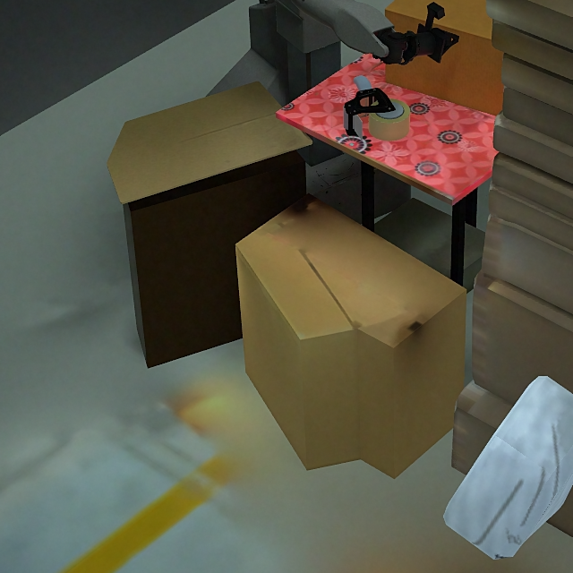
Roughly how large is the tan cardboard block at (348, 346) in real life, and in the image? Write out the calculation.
Physical size ≈ 65.6 cm
Edges: (345, 462), (352, 219)
Size in the image = √((352 - 345)² + (462 - 219)²) = 243 px
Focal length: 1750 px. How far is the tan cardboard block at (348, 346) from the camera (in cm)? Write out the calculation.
Depth = focal length · physical size / size in the image = 1750 · 65.6 / 243 = 472.4 cm
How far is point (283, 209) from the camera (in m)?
4.90
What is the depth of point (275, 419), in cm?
485.3
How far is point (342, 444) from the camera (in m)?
4.67
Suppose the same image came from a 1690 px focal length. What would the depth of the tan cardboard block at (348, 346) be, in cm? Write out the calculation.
Depth = focal length · physical size / size in the image = 1690 · 65.6 / 243 = 456.2 cm
